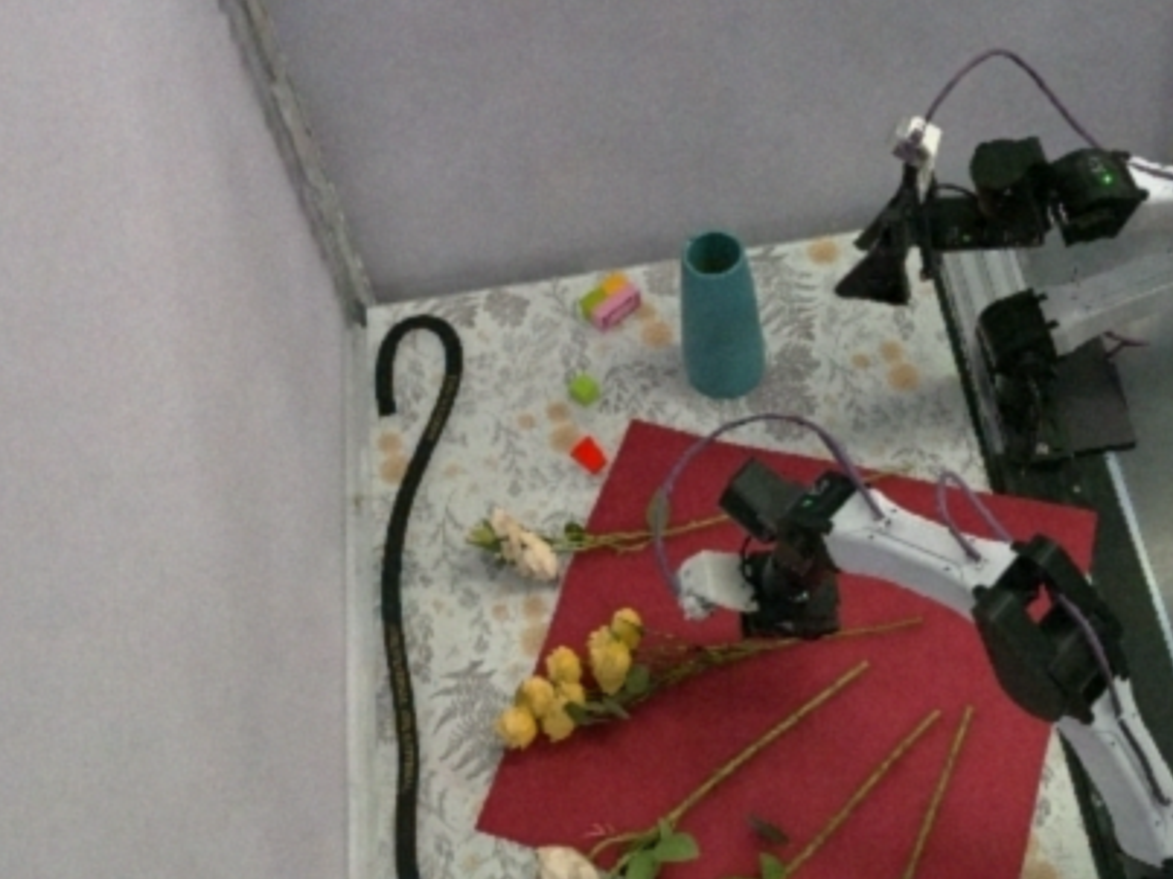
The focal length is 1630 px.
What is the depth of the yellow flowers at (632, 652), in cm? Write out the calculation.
Physical span ≈ 9.6 cm
Endpoints: (614, 611), (651, 694)
Span in pixels = √((651 - 614)² + (694 - 611)²) = 91 px
Distance = focal length × physical span / span in pixels = 1630 × 9.6 / 91 = 172.0 cm
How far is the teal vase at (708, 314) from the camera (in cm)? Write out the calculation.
Physical span ≈ 8.8 cm
Endpoints: (681, 316), (759, 312)
Span in pixels = √((759 - 681)² + (316 - 312)²) = 78 px
Distance = focal length × physical span / span in pixels = 1630 × 8.8 / 78 = 183.9 cm
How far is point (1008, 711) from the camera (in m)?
1.680
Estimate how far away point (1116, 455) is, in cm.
184.0
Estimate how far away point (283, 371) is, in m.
1.704
